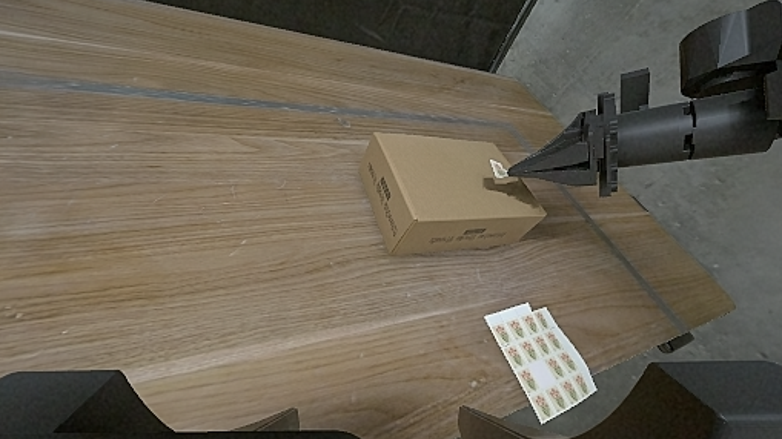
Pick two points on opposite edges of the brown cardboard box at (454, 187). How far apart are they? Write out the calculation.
True span ≈ 21.7 cm
Opposite edges: (367, 195), (523, 181)
Span in the image = √((523 − 367)² + (195 − 181)²) = 157 px
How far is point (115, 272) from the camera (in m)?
0.268
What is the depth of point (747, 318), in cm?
56.1
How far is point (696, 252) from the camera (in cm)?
61.5
